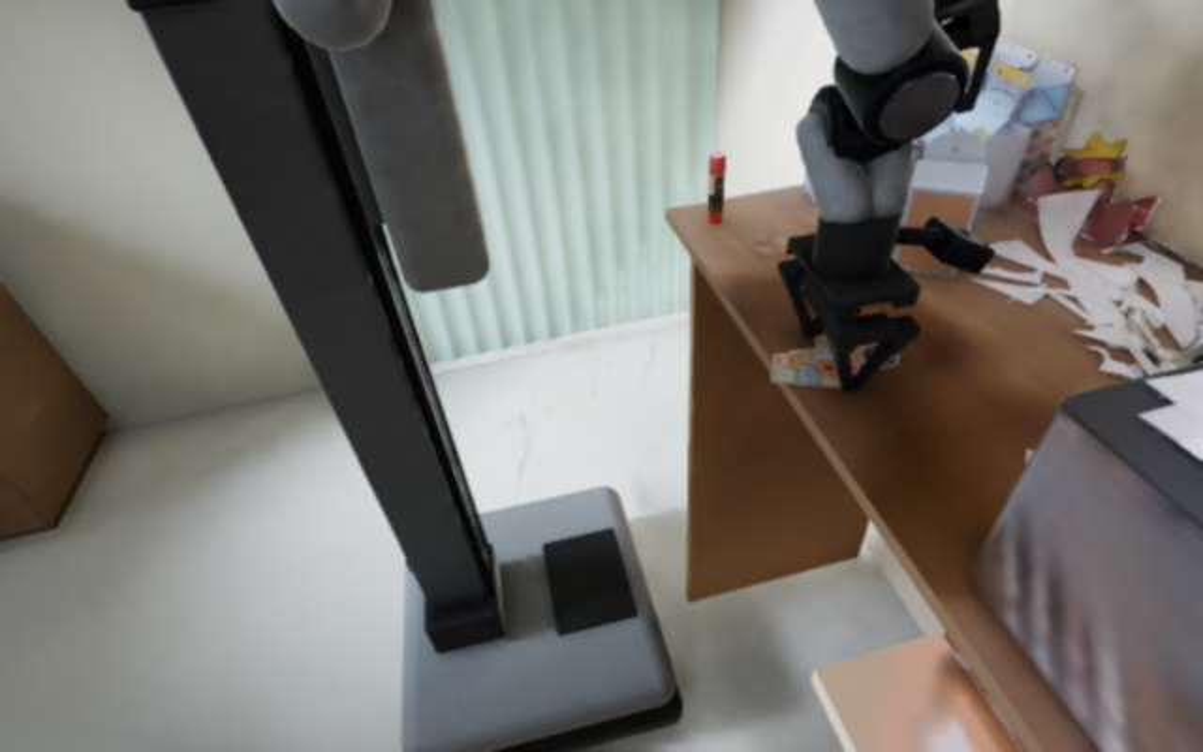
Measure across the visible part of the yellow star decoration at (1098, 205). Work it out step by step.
Actual span ≈ 11.9 cm
Edge pixels: (1064, 148), (1120, 240)
Apparent span = √((1120 − 1064)² + (240 − 148)²) = 108 px
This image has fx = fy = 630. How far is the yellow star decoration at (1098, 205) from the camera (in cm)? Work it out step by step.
Depth = focal length × actual span / apparent span = 630 × 11.9 / 108 = 69.4 cm
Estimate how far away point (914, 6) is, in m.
0.332
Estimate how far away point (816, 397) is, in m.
0.532
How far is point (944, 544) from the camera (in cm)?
41.7
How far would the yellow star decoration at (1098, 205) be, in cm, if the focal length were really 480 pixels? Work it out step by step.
Depth = focal length × actual span / apparent span = 480 × 11.9 / 108 = 52.9 cm
